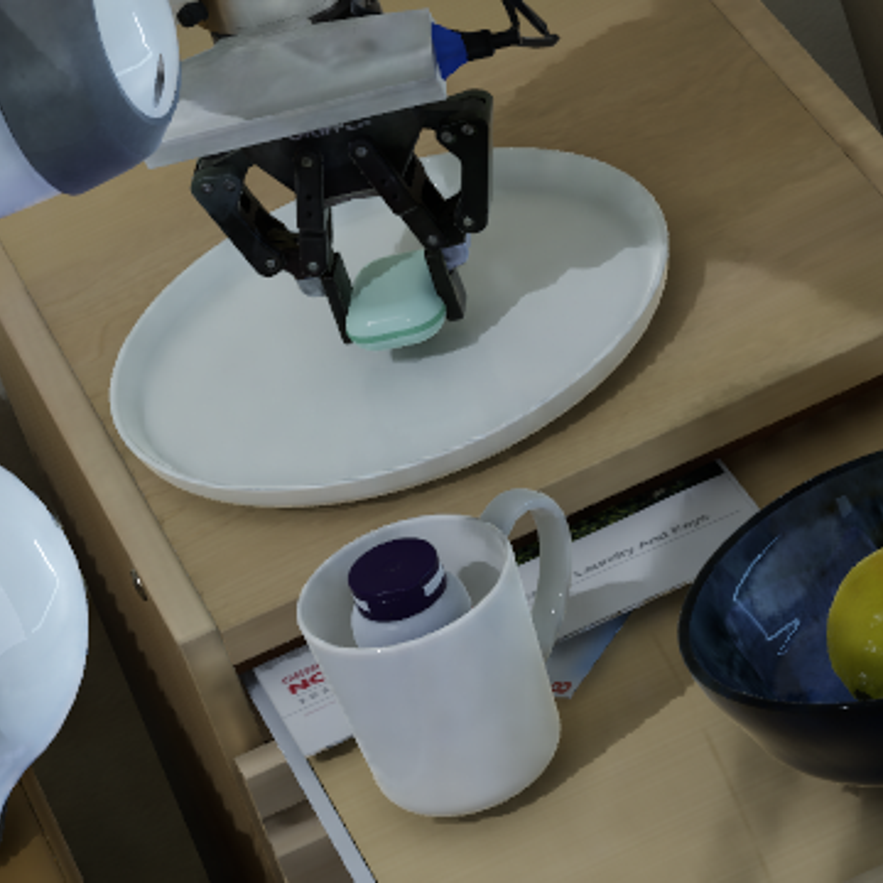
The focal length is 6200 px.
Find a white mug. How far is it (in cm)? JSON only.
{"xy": [450, 734], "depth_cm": 250.1}
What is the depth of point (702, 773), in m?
2.51
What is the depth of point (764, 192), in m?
2.80
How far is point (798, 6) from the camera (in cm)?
325.3
